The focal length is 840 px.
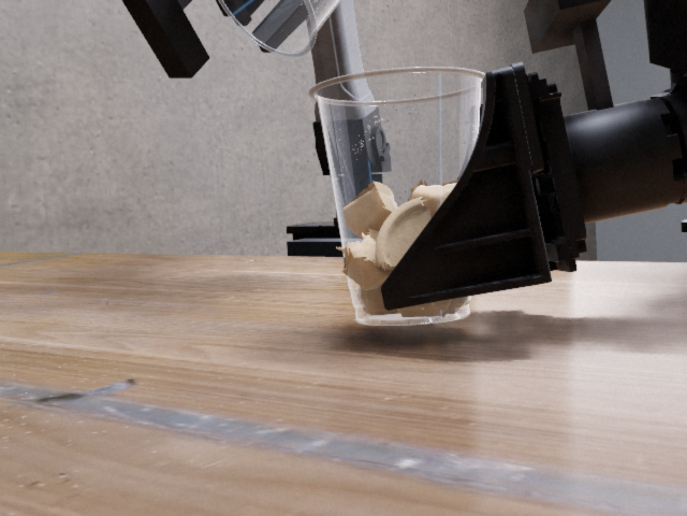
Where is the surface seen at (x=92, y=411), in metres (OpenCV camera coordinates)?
(-0.102, 0.062, 0.342)

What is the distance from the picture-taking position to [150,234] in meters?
1.46

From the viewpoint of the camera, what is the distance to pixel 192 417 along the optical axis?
0.33 m

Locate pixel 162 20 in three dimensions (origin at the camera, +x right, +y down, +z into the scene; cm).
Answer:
(-13.1, -17.1, 61.1)

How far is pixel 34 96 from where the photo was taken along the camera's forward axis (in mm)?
1275

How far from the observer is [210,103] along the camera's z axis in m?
1.58

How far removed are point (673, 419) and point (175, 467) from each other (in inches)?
6.58

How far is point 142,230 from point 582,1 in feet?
3.76

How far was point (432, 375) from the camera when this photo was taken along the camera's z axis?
1.196 ft

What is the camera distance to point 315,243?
1.05 m

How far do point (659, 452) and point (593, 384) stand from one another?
79 mm

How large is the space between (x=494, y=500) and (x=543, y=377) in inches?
5.05

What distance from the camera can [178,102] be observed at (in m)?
1.51

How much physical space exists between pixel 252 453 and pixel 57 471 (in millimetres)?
63

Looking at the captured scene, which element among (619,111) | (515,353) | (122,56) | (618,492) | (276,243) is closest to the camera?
(618,492)

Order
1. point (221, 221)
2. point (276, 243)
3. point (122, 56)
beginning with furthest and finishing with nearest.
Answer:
point (276, 243)
point (221, 221)
point (122, 56)

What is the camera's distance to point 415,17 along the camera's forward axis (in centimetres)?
219.4

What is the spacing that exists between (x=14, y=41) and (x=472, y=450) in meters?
1.18

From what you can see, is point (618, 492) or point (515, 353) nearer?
point (618, 492)

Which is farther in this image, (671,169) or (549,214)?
(549,214)

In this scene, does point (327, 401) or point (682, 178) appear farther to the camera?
point (682, 178)

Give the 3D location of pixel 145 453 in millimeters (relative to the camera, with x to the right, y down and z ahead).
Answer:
(-67, 66, 287)

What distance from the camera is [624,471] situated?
0.24 m
